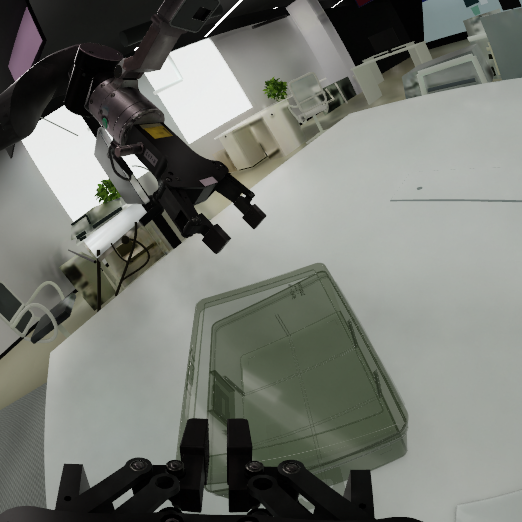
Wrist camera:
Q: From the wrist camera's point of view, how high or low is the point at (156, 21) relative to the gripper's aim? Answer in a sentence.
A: According to the wrist camera, the point at (156, 21) sits relative to the claw's center line at 0.27 meters up.
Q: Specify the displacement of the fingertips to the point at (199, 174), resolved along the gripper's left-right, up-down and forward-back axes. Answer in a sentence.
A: The gripper-frame move from the fingertips to the point at (199, 174) is 0.02 meters left, 0.13 meters up and 0.17 meters forward.
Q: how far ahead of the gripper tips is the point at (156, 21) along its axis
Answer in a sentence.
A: The forward offset of the point at (156, 21) from the gripper's fingertips along the gripper's axis is 0.11 meters.
